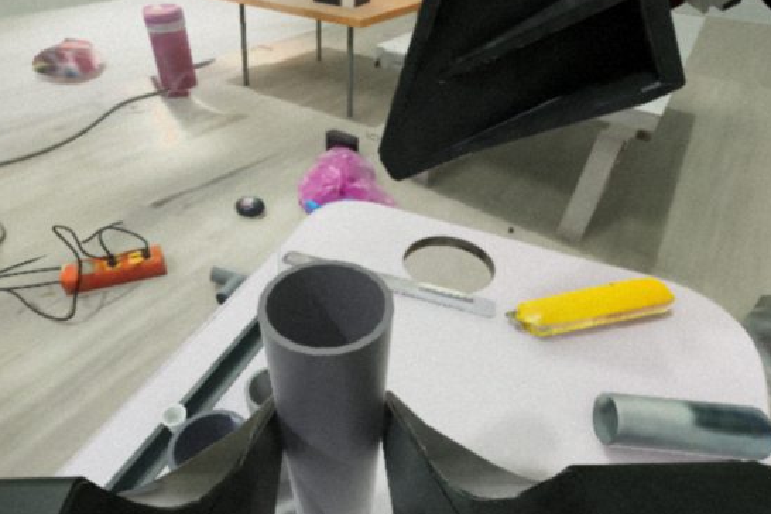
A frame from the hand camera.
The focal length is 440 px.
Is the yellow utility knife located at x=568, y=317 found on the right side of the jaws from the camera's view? yes
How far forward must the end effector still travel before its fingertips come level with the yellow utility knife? 5.9 inches
